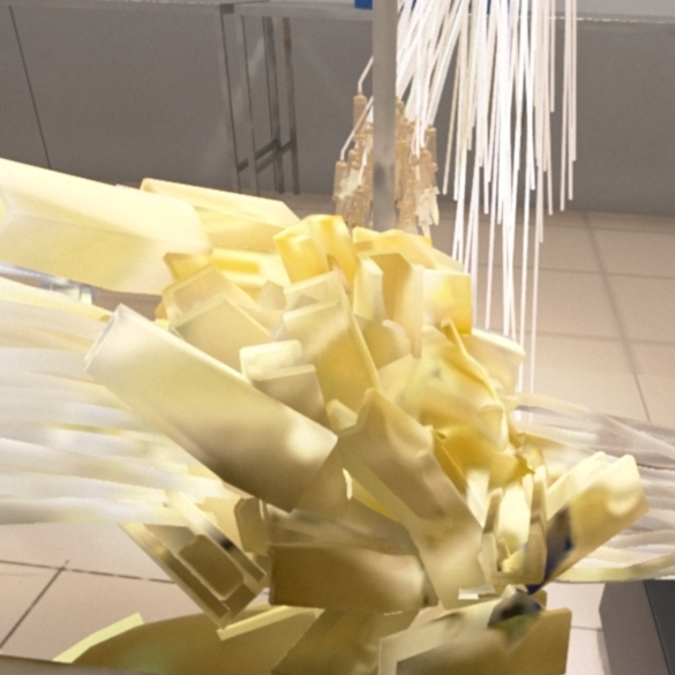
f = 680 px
Say the depth of pixel (432, 477). Answer in a sentence. From the viewpoint of this photo, pixel (432, 477) is 112 mm away.
Along the viewing direction, how far away is pixel (358, 405)? Answer in a sentence. Along the camera's viewing axis, pixel (358, 405) is 115 mm out.
Tell me how far into the scene pixel (364, 445) sits, measured from the camera. Answer in a sentence. Pixel (364, 445) is at a depth of 105 mm.
Pixel (149, 409) is how far from pixel (406, 532)? Answer in a sentence. The vector from pixel (406, 532) to pixel (149, 409) has a length of 53 mm.
Between pixel (160, 424) and pixel (406, 532), which is nearer the lens? Answer in a sentence. Measured from the camera, the closer of pixel (406, 532) and pixel (160, 424) is pixel (160, 424).
How far is it from pixel (365, 569) over to pixel (432, 477)? Answer in a sentence. The segment joining pixel (365, 569) and pixel (432, 477) has a length of 20 mm.
what is distance of pixel (365, 569) to the camera
Answer in a sentence. Pixel (365, 569) is at a depth of 114 mm.
